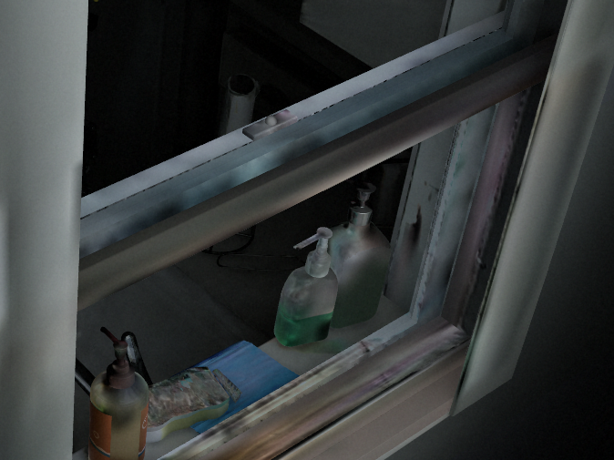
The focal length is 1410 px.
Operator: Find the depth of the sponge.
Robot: Approx. 1.63m
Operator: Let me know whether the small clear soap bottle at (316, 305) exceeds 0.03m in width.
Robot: Yes
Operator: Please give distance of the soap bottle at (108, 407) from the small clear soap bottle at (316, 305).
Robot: Approx. 0.34m
